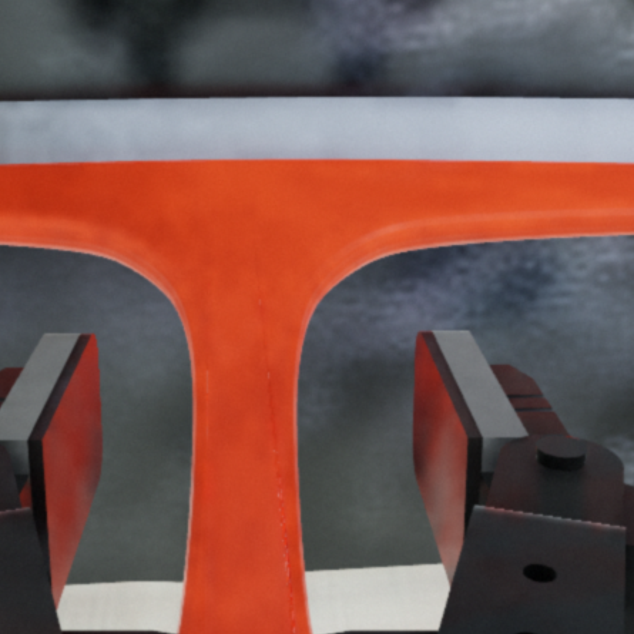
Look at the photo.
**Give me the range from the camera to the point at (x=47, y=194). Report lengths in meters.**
Around 0.195 meters

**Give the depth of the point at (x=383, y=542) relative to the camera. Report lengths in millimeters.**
Around 274 millimeters

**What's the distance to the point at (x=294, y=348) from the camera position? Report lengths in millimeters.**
Around 176 millimeters

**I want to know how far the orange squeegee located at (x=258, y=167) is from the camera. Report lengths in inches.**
Around 7.9 inches

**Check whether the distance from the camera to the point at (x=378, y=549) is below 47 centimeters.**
Yep

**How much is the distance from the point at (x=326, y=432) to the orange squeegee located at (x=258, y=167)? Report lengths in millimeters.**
Around 79 millimeters

